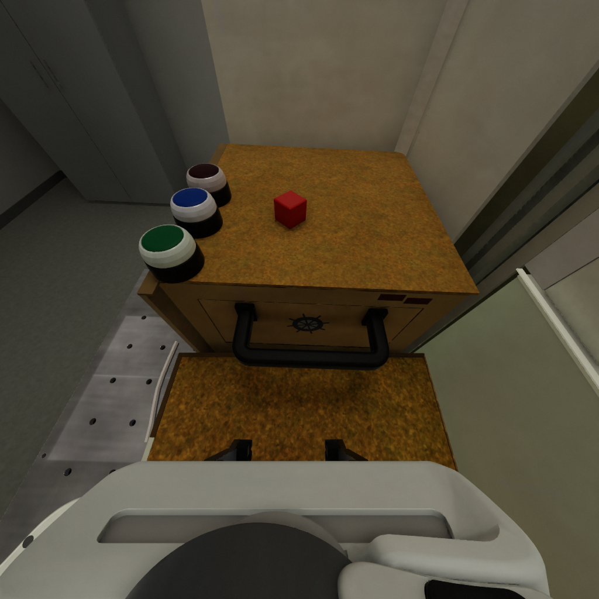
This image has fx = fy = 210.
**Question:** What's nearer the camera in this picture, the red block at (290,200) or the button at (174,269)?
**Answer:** the button

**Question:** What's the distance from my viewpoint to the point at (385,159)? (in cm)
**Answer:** 47.3 centimeters

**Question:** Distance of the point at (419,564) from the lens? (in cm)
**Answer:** 6.5 centimeters

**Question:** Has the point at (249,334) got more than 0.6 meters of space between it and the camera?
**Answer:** no

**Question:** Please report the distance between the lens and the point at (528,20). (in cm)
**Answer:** 22.7 centimeters

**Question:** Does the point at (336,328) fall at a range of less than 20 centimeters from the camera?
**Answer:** no

